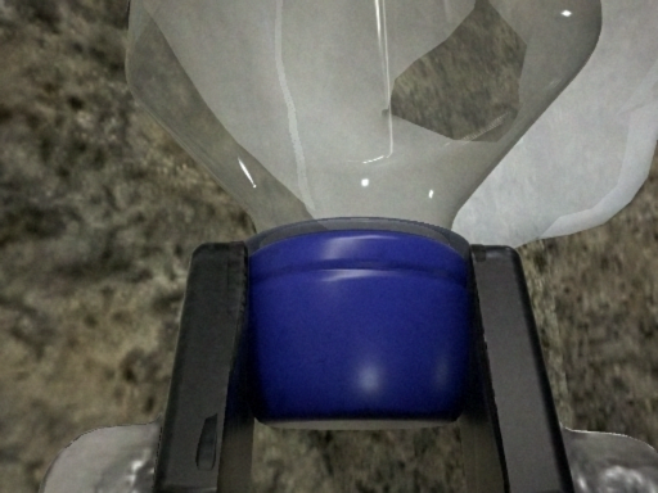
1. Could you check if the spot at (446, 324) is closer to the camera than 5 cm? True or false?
False.
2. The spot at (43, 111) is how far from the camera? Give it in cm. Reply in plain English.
Maybe 18.0 cm.
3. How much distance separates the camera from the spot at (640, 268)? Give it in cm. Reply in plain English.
It's about 27.7 cm away.
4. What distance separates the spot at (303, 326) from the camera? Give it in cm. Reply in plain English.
Maybe 8.3 cm.
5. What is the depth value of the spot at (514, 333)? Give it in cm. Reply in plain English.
Its depth is about 8.2 cm.
